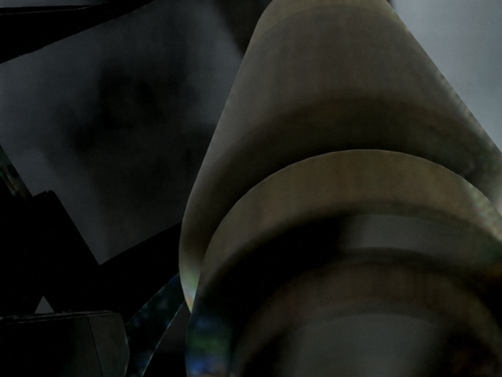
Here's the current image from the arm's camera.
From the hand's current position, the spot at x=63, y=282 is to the left.
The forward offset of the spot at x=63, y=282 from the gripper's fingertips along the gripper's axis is 3.7 inches.
